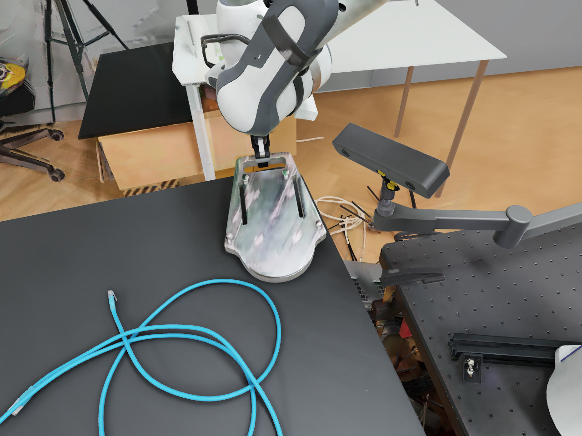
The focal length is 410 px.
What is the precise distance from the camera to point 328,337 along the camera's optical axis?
645mm

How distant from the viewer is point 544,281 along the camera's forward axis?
2.260ft

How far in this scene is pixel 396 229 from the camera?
0.625 metres

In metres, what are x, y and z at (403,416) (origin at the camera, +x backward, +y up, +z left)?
(-0.563, -0.276, -0.156)

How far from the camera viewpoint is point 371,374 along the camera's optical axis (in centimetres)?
60.4

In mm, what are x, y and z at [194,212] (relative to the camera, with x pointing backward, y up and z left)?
(-837, 11, 199)

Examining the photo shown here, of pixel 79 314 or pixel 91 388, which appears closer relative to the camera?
pixel 91 388

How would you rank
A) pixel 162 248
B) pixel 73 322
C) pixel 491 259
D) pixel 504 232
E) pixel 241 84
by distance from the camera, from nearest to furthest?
pixel 241 84, pixel 504 232, pixel 73 322, pixel 491 259, pixel 162 248

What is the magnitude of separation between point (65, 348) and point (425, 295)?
58.3 centimetres

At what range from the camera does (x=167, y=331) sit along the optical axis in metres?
0.655

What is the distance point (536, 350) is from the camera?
0.583m

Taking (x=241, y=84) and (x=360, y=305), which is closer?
(x=241, y=84)

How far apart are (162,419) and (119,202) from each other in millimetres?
469

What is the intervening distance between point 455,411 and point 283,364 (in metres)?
0.249

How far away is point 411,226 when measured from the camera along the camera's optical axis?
0.617m

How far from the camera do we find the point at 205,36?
61.5 cm

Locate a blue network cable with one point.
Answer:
[29,392]

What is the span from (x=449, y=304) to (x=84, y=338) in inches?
23.27
